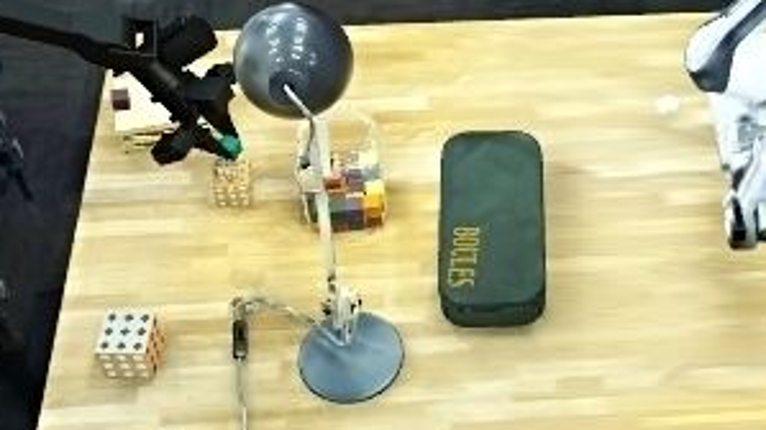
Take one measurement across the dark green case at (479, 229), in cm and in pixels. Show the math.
Actual size: about 15.9 cm
Opposite edges: (438, 229), (545, 229)
Apparent size = 545 - 438 = 107 px
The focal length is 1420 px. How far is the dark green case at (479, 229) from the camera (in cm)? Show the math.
Distance = focal length * actual size / apparent size = 1420 * 15.9 / 107 = 211.0 cm
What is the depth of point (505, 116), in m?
2.363
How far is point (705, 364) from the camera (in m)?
2.065
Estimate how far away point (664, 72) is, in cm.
243.7
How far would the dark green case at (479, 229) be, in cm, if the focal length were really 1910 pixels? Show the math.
Distance = focal length * actual size / apparent size = 1910 * 15.9 / 107 = 283.8 cm
